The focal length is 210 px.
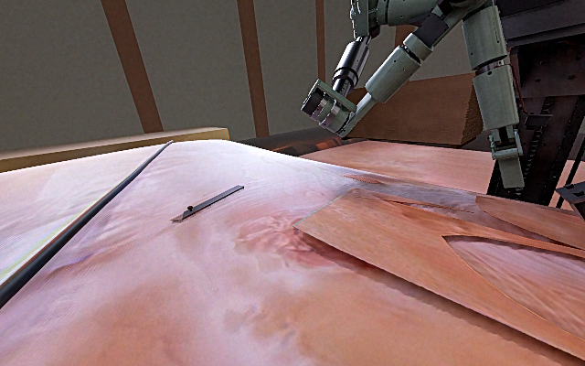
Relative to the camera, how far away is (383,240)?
0.253 metres

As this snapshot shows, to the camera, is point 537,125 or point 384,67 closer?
point 537,125

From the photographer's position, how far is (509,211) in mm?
338

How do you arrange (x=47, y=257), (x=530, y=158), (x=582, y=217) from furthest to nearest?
(x=530, y=158)
(x=47, y=257)
(x=582, y=217)

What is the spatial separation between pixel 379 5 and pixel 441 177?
1.358 meters

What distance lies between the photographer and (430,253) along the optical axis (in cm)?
22.8

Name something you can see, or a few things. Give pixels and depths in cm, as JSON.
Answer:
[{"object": "orange sheet", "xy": [392, 249], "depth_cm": 23.6}, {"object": "dark rectangular bar", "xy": [192, 209], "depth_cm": 39.2}, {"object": "long round black rod", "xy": [45, 256], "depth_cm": 28.1}]

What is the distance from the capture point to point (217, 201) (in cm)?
42.0

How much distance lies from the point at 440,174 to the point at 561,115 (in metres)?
1.083

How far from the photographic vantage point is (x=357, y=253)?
0.229m

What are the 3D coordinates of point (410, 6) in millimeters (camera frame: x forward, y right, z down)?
(536, 309, -460)

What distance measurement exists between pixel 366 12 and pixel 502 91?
0.448 meters

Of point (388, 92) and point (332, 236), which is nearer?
point (332, 236)

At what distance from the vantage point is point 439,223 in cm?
29.2

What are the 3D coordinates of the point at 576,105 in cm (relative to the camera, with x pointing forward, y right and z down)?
(52.9, 73.1, -19.9)

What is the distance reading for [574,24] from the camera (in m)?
0.360

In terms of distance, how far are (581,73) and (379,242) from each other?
710 mm

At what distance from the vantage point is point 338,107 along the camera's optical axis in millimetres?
500
